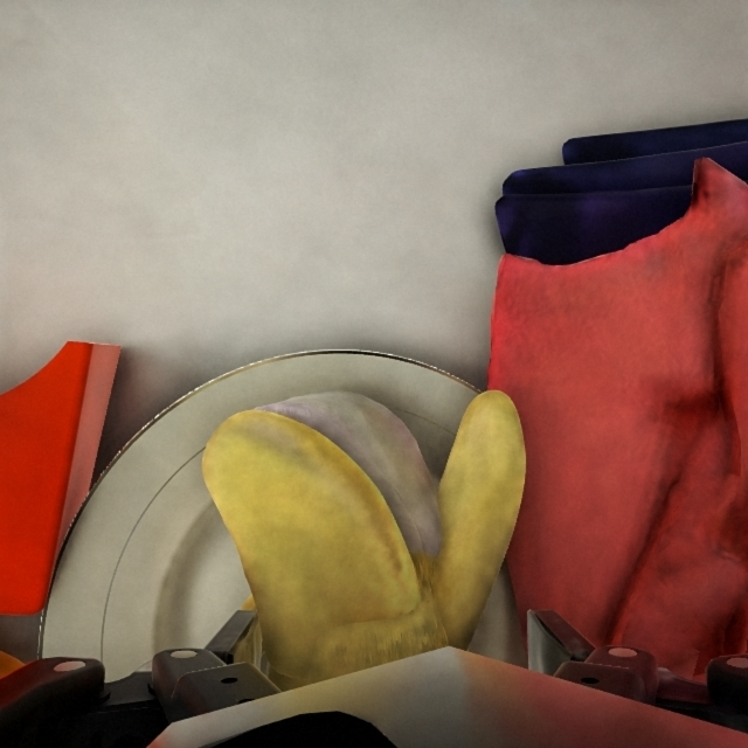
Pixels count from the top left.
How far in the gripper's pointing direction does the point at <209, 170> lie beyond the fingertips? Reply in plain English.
About 2.3 cm.
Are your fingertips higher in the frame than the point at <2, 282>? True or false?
False.
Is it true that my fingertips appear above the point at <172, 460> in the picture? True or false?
False.
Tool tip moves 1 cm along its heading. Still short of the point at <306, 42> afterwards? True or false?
true
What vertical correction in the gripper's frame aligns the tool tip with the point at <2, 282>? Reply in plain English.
It's 9.7 cm up in the gripper's frame.
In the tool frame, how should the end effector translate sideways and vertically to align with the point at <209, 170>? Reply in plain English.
Move 5.6 cm left and 13.5 cm up.
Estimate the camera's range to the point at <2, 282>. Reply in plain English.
It's roughly 19.2 cm from the lens.
